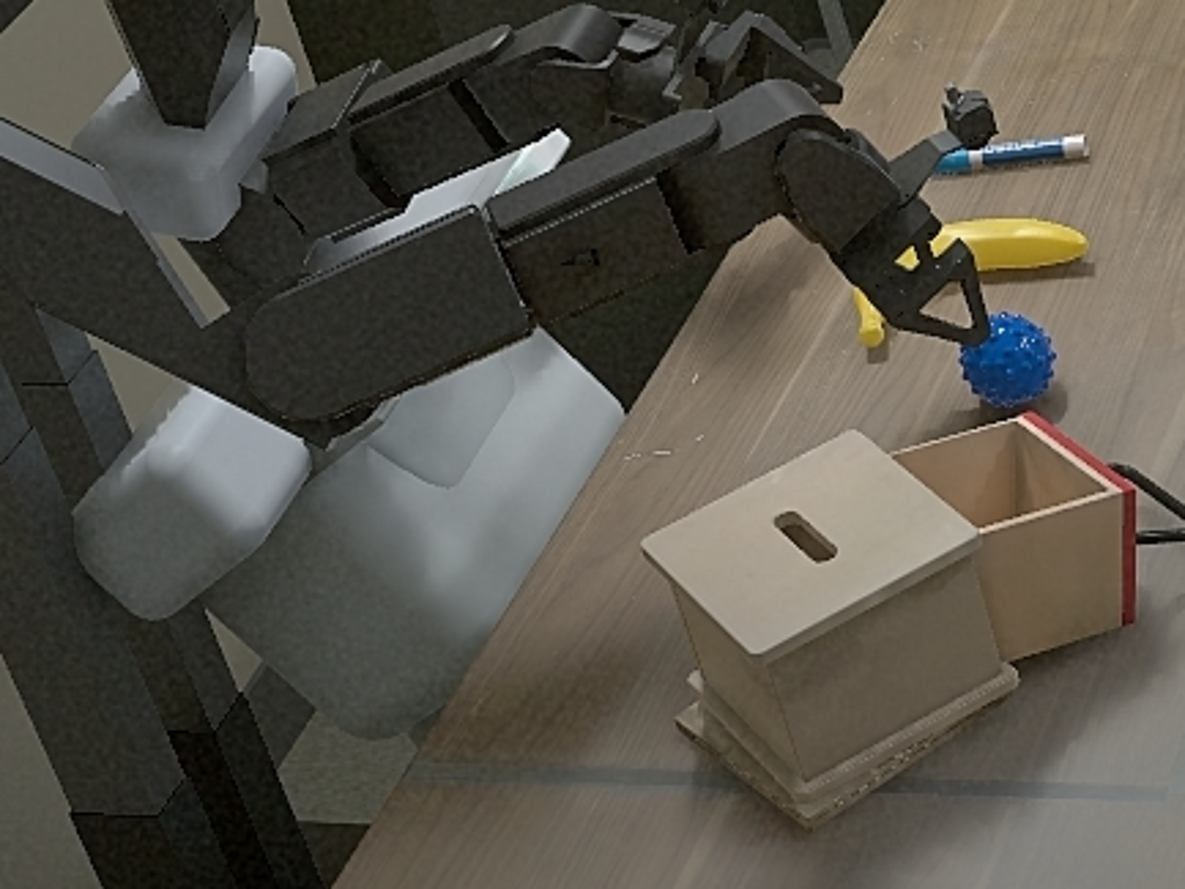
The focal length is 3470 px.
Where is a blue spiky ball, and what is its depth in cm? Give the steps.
Position in the image: (1005, 373)
Edge pixels: (979, 393), (1038, 328)
Span in the image = √((1038 - 979)² + (393 - 328)²) = 88 px
Physical span ≈ 5.7 cm
Distance from the camera = focal length · physical span / span in the image = 3470 · 5.7 / 88 = 224.8 cm
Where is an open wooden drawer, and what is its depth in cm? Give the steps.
Position in the image: (1030, 521)
Edge pixels: (1011, 419), (1122, 626)
Span in the image = √((1122 - 1011)² + (626 - 419)²) = 235 px
Physical span ≈ 14.3 cm
Distance from the camera = focal length · physical span / span in the image = 3470 · 14.3 / 235 = 211.2 cm
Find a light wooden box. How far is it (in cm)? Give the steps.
Position in the image: (882, 619)
Edge pixels: (763, 476), (907, 749)
Span in the image = √((907 - 763)² + (749 - 476)²) = 309 px
Physical span ≈ 18.2 cm
Distance from the camera = focal length · physical span / span in the image = 3470 · 18.2 / 309 = 204.4 cm
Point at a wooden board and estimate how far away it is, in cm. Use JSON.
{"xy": [830, 805], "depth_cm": 195.1}
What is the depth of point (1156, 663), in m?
2.000
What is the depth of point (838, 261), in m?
2.160
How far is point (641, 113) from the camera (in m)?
2.404
